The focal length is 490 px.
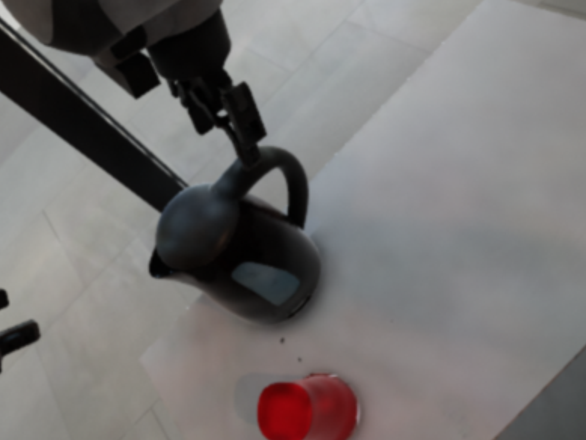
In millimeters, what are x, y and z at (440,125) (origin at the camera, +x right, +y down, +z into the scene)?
(210, -137, 746)

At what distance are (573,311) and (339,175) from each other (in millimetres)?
340

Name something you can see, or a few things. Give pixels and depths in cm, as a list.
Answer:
- red cup (335,406): 57.2 cm
- black kettle (229,225): 54.8 cm

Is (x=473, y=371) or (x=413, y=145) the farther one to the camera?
(x=413, y=145)

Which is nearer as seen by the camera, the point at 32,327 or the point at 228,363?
the point at 32,327

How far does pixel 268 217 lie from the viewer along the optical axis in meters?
0.601

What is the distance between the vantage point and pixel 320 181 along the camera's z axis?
78.3 centimetres

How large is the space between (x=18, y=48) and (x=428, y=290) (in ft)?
1.790

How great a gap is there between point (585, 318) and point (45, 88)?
0.627 meters

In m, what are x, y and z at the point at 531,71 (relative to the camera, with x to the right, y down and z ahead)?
(0.325, -0.207, 0.730)

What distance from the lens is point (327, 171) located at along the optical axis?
2.580 ft

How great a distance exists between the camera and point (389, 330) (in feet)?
2.116

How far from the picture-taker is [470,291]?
24.83 inches

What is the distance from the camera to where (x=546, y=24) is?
0.754m

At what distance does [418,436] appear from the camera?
0.584 m

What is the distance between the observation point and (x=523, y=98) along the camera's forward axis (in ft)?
2.349

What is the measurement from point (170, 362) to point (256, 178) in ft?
1.128
